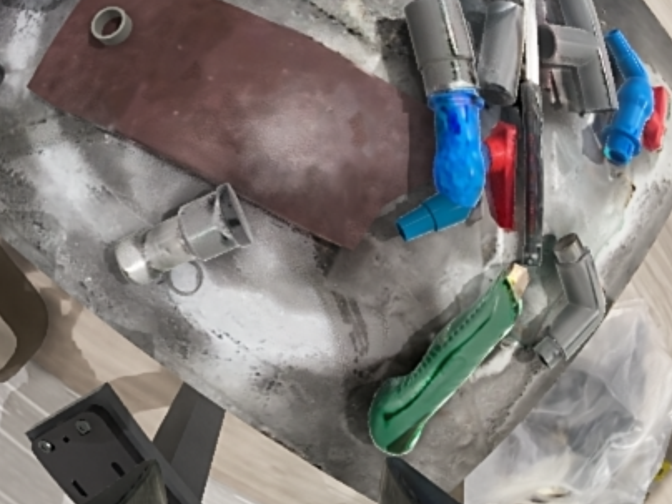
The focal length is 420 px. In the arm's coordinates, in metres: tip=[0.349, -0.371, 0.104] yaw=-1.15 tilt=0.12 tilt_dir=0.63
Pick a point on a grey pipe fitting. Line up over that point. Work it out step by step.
Grey pipe fitting: at (138, 261)
Spot straight below the gripper: (277, 314)
Error right in the picture ≈ -0.070 m
Error up in the picture ≈ 0.037 m
Picture right, in the arm's axes = (cos(yaw), sin(yaw)) = (cos(-1.15), sin(-1.15)) = (0.408, -0.913)
Picture up, in the arm's axes = (-sin(yaw), cos(yaw)) = (0.913, 0.408)
Move = error right × picture right + error up × picture up = -0.070 × (0.408, -0.913) + 0.037 × (0.913, 0.408) = (0.005, 0.079) m
New position = tip + move = (0.349, -0.371) + (0.005, 0.079) = (0.354, -0.292) m
Distance to move = √(0.005² + 0.079²) = 0.079 m
Lined up before moving (within 0.02 m)? 0.079 ≥ 0.02, so no
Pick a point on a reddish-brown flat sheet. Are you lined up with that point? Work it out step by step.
Reddish-brown flat sheet: at (295, 132)
Spot straight below the gripper: (277, 314)
Error right in the picture ≈ 0.011 m
Error up in the picture ≈ 0.103 m
Picture right, in the arm's axes = (cos(yaw), sin(yaw)) = (cos(-1.15), sin(-1.15)) = (0.408, -0.913)
Picture up, in the arm's axes = (-sin(yaw), cos(yaw)) = (0.913, 0.408)
Move = error right × picture right + error up × picture up = 0.011 × (0.408, -0.913) + 0.103 × (0.913, 0.408) = (0.099, 0.032) m
New position = tip + move = (0.349, -0.371) + (0.099, 0.032) = (0.448, -0.339) m
Distance to move = √(0.099² + 0.032²) = 0.104 m
Lined up (within 0.02 m)? 0.104 ≥ 0.02, so no
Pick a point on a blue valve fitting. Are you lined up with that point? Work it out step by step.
Blue valve fitting: at (486, 158)
Spot straight below the gripper: (277, 314)
Error right in the picture ≈ 0.114 m
Error up in the picture ≈ 0.091 m
Picture right, in the arm's axes = (cos(yaw), sin(yaw)) = (cos(-1.15), sin(-1.15)) = (0.408, -0.913)
Picture up, in the arm's axes = (-sin(yaw), cos(yaw)) = (0.913, 0.408)
Move = error right × picture right + error up × picture up = 0.114 × (0.408, -0.913) + 0.091 × (0.913, 0.408) = (0.130, -0.067) m
New position = tip + move = (0.349, -0.371) + (0.130, -0.067) = (0.479, -0.438) m
Distance to move = √(0.130² + (-0.067)²) = 0.146 m
Lined up (within 0.02 m)? 0.146 ≥ 0.02, so no
